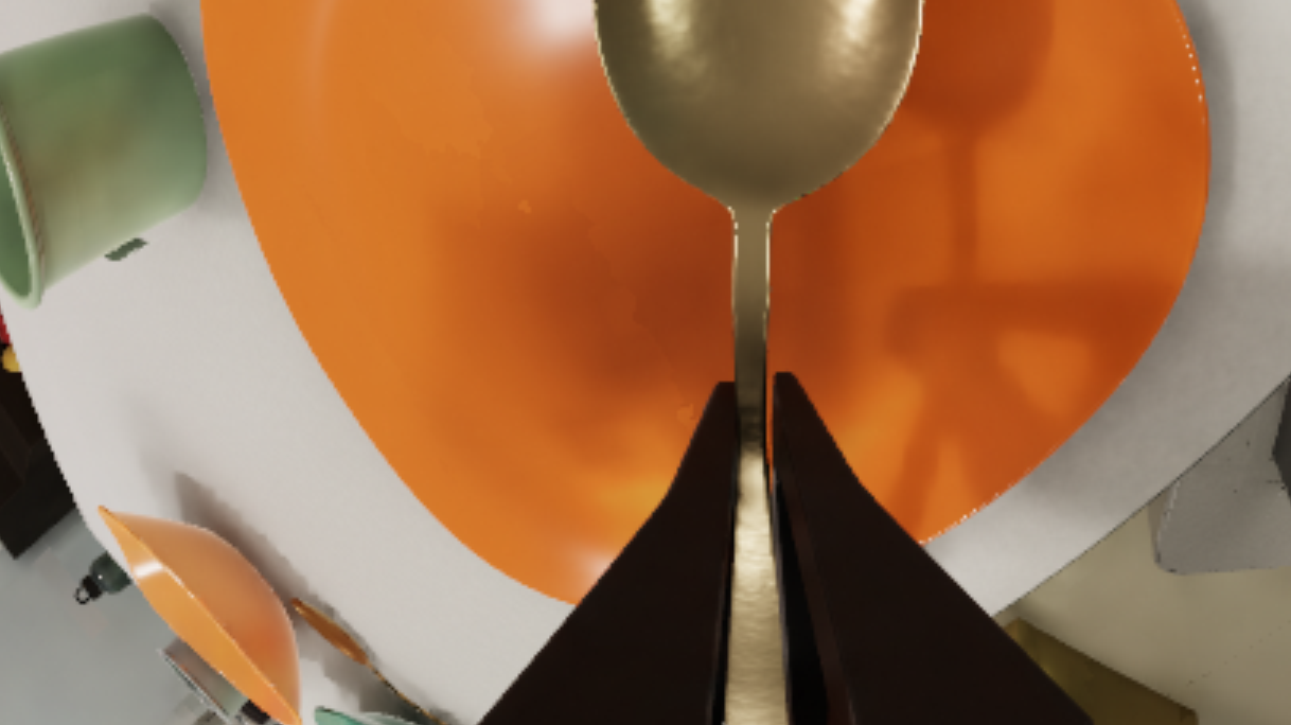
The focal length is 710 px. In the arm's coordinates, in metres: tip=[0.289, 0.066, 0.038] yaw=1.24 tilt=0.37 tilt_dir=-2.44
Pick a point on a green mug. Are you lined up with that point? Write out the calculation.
Green mug: at (52, 179)
Where the gripper would land: (806, 300)
Gap right in the image: about -0.205 m
Gap up in the image: about 0.035 m
Image right, in the arm's axes = (cos(yaw), sin(yaw)) = (cos(1.24), sin(1.24)) = (0.325, 0.946)
Image up, in the arm's axes = (-sin(yaw), cos(yaw)) = (-0.946, 0.325)
Move = gap right * image right + gap up * image up = -0.205 * (0.325, 0.946) + 0.035 * (-0.946, 0.325) = (-0.100, -0.183) m
Target = tip + move = (0.289, 0.066) + (-0.100, -0.183) = (0.189, -0.117) m
Distance to move = sqrt((-0.100)^2 + (-0.183)^2) = 0.209 m
Lined up (within 0.02 m)? 0.209 >= 0.02, so no
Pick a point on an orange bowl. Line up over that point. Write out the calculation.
Orange bowl: at (195, 570)
Where the gripper would land: (806, 300)
Gap right in the image: about -0.341 m
Gap up in the image: about -0.225 m
Image right, in the arm's axes = (cos(yaw), sin(yaw)) = (cos(1.24), sin(1.24)) = (0.325, 0.946)
Image up, in the arm's axes = (-sin(yaw), cos(yaw)) = (-0.946, 0.325)
Move = gap right * image right + gap up * image up = -0.341 * (0.325, 0.946) + (-0.225) * (-0.946, 0.325) = (0.102, -0.396) m
Target = tip + move = (0.289, 0.066) + (0.102, -0.396) = (0.391, -0.330) m
Distance to move = sqrt(0.102^2 + (-0.396)^2) = 0.409 m
Lined up already (within 0.02 m)? 0.409 >= 0.02, so no
